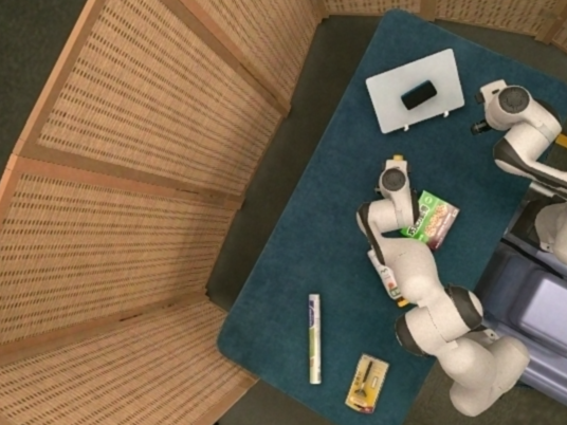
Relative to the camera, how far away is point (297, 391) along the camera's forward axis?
2.105m

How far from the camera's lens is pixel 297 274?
2121mm

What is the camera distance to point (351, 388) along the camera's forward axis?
206.0 cm

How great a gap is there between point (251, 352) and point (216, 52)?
1058 mm

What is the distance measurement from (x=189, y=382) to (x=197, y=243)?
75.7 cm

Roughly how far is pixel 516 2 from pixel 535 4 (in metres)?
0.073

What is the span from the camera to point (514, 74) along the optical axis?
1992mm

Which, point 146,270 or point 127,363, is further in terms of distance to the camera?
point 146,270

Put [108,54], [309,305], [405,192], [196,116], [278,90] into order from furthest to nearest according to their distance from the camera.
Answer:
[278,90] > [309,305] > [196,116] > [405,192] > [108,54]

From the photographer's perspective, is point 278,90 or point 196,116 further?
point 278,90

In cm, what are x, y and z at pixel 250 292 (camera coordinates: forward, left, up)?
(215.5, 12.1, -29.0)

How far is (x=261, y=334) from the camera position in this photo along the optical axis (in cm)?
214.0

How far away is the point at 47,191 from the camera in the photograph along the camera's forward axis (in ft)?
4.571

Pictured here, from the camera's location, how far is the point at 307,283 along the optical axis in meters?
2.113

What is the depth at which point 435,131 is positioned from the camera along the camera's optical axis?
2040 mm

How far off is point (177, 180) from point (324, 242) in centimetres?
56.3

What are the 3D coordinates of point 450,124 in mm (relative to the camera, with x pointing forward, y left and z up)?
(2031, -578, 306)

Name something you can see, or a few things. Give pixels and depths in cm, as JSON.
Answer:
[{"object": "packaged razor", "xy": [366, 384], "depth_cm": 203.7}, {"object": "small whiteboard", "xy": [447, 91], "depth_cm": 195.1}]
